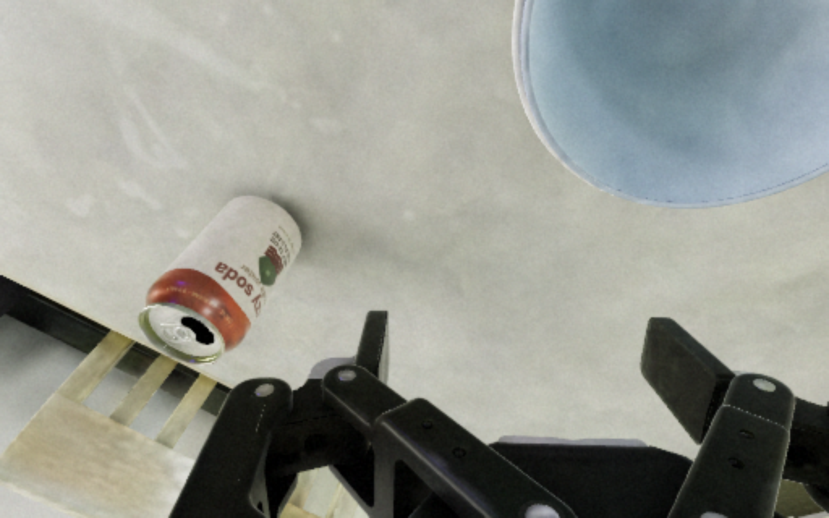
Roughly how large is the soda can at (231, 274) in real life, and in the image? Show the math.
Actual size ≈ 12.6 cm
Edge pixels: (161, 352), (288, 213)
Apparent size = √((288 − 161)² + (352 − 213)²) = 188 px
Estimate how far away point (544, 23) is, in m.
0.202
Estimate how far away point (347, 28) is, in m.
0.269
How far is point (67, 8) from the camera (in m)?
0.294
